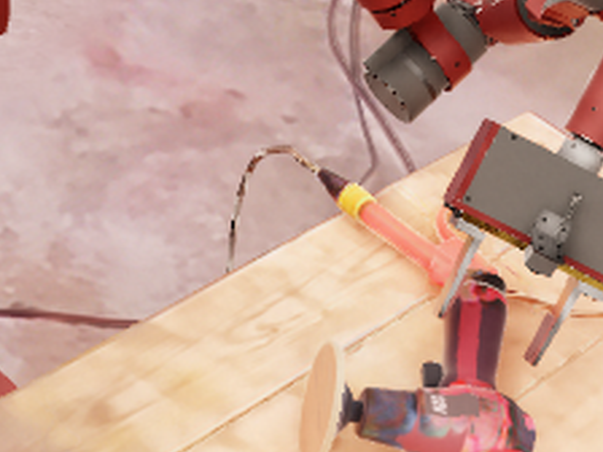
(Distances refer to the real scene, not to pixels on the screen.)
Operator: Distance of point 558,391 relative to point 477,173?
Robot: 0.20 m.
Operator: What's the distance to point 22,170 from the camera position?
Robot: 2.63 m.
Operator: Report the point-to-point distance between point 493,146 and point 22,170.
Robot: 1.47 m.
